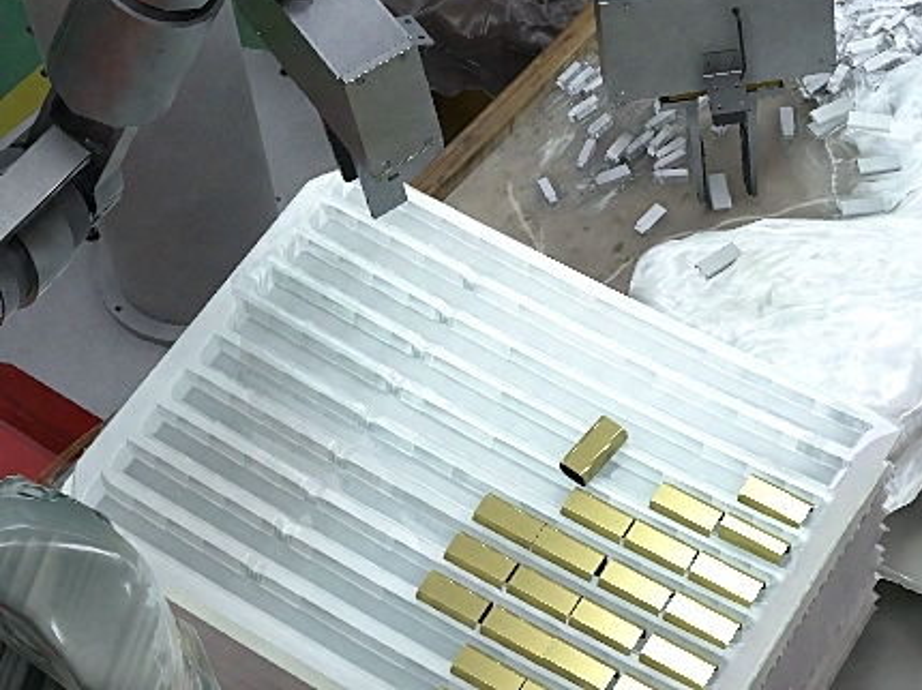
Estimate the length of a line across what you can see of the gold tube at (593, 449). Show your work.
Real size ≈ 4.1 cm
Opposite edges: (569, 477), (617, 424)
Size in pixels = √((617 − 569)² + (477 − 424)²) = 72 px
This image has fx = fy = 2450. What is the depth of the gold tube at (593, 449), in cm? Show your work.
Distance = focal length × real size / size in pixels = 2450 × 4.1 / 72 = 139.5 cm
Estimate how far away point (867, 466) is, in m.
1.39
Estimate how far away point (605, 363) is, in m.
1.46
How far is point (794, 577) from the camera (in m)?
1.35
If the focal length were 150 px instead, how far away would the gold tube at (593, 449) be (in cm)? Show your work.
Distance = focal length × real size / size in pixels = 150 × 4.1 / 72 = 8.5 cm
